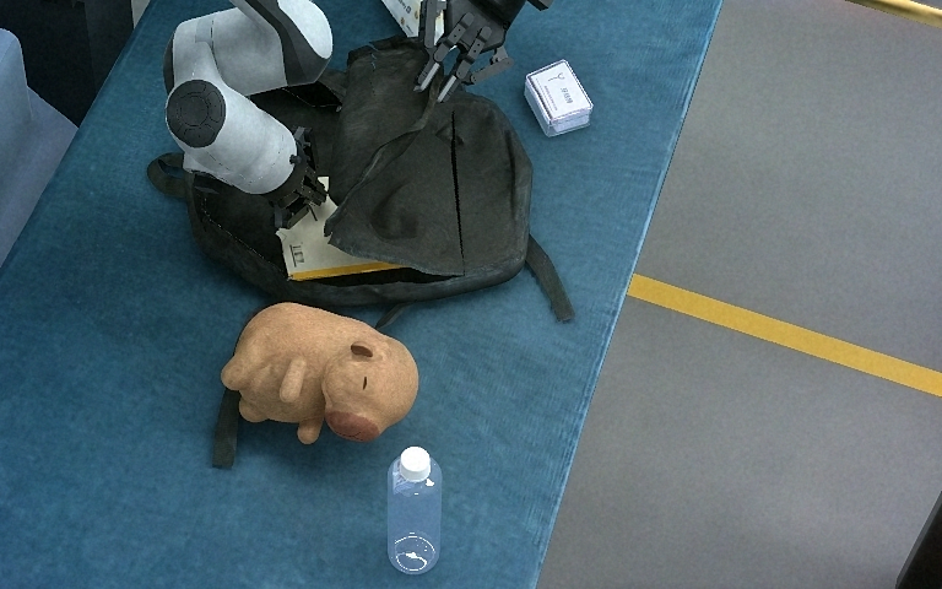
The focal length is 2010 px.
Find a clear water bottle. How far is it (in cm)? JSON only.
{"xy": [417, 504], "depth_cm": 207.8}
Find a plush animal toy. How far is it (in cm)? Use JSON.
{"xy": [348, 369], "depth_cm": 217.0}
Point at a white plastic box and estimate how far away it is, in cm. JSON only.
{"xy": [562, 115], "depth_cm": 254.5}
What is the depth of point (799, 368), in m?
3.331
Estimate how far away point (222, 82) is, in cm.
215.6
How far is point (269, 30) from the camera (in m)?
2.124
